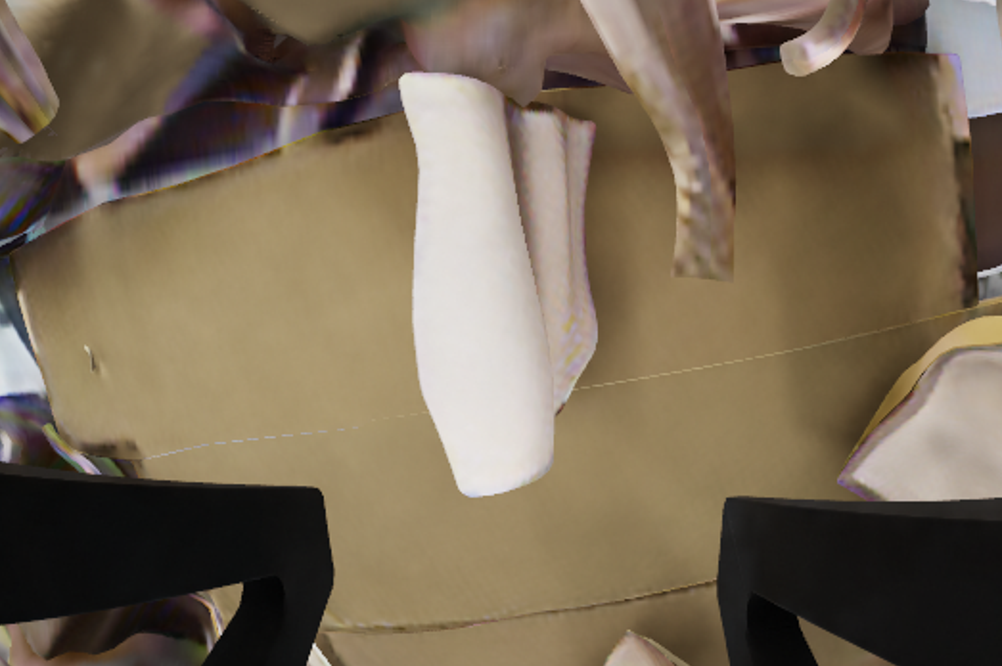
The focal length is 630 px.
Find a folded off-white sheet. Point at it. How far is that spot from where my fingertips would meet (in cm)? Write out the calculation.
Where the fingertips would meet: pixel (518, 548), depth ≈ 7.4 cm
Folded off-white sheet: pixel (514, 351), depth ≈ 13.6 cm
Ahead = object depth - fingertip depth = 13.6 - 7.4 = 6.2 cm
Right of the fingertips ≈ -0.7 cm
Down from the fingertips ≈ -1.8 cm
Total distance = sqrt(ahead^2 + right^2 + down^2) = sqrt(6.2^2 + (-0.7)^2 + (-1.8)^2) = 6.5 cm
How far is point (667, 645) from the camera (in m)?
0.244
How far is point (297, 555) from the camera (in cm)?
6.4
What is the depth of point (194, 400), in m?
0.217
